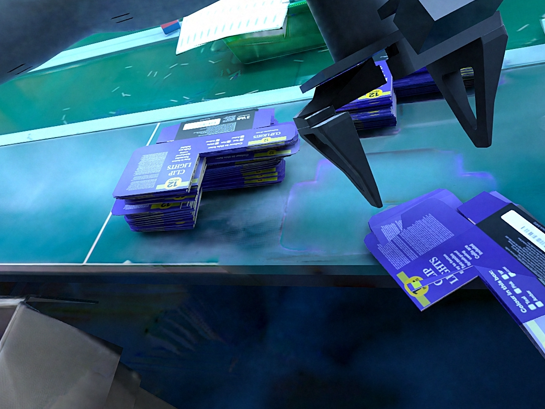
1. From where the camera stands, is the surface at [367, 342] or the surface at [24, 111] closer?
the surface at [24, 111]
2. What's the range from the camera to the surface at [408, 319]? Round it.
about 110 cm
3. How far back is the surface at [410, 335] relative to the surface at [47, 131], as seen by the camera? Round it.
about 26 cm
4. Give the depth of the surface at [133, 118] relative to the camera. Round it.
about 74 cm
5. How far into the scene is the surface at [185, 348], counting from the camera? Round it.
about 124 cm
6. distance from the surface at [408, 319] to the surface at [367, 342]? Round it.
about 13 cm
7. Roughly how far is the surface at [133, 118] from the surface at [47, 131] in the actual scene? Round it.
about 22 cm
